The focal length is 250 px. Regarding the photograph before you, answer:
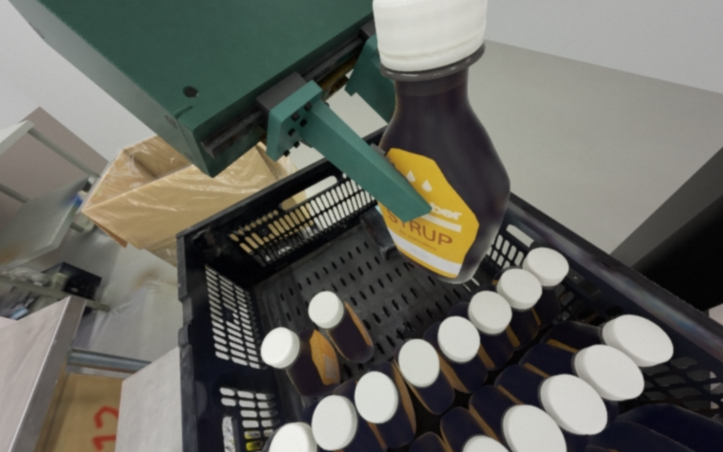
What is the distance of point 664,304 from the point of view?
0.197 meters

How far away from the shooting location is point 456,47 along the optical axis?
0.242 feet

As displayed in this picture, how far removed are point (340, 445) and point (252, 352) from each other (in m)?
0.307

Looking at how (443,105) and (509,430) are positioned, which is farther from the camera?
(509,430)

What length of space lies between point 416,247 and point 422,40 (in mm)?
121

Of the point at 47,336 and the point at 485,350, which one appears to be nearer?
the point at 485,350

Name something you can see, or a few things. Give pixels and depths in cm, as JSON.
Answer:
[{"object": "syrup bottle", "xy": [468, 226], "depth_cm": 12.0}]

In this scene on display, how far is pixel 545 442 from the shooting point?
0.182 meters

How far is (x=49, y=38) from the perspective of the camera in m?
0.095

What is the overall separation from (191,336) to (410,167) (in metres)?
0.308

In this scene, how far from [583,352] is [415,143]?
9.50 inches

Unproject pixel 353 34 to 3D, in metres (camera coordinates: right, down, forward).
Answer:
(-0.003, -0.101, 0.125)

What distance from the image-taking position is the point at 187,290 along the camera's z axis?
1.046ft

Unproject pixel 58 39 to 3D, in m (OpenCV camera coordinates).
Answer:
(-0.110, -0.069, 0.089)

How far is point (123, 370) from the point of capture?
78.0cm

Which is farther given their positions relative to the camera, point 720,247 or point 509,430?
point 720,247

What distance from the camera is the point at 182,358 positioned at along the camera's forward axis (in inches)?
10.54

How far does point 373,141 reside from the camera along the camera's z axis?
0.427 meters
